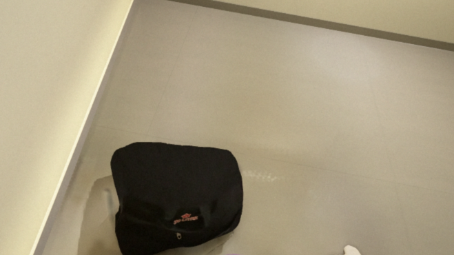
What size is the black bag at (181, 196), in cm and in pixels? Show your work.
Physical span ≈ 42.2 cm
Opposite edges: (119, 201), (243, 192)
Apparent span = √((243 − 119)² + (201 − 192)²) = 124 px
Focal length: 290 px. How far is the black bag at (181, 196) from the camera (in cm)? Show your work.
Distance from the camera = focal length × physical span / apparent span = 290 × 42.2 / 124 = 98.7 cm
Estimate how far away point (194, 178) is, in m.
0.957
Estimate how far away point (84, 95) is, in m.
1.289
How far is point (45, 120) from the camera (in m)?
0.981
